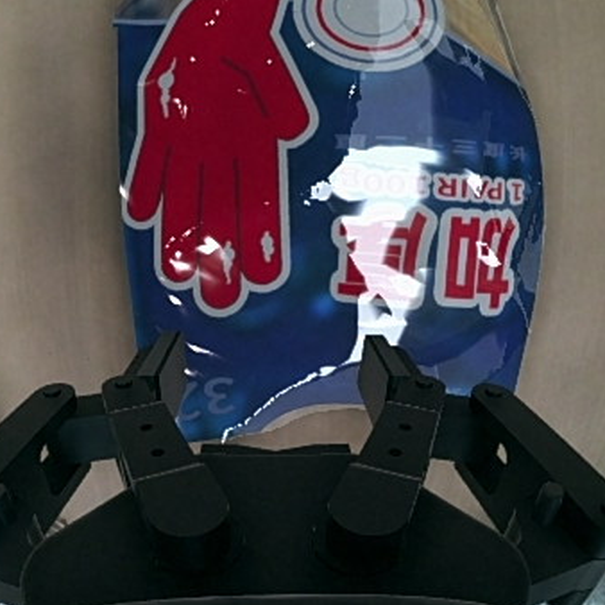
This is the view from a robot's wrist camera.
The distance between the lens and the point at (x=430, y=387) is 4.3 in.
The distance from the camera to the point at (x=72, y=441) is 3.9 in.
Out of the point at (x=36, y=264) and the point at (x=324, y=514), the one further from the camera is the point at (x=36, y=264).
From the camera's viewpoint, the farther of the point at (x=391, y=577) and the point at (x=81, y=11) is the point at (x=81, y=11).
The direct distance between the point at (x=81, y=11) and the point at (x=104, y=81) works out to 1.3 in.
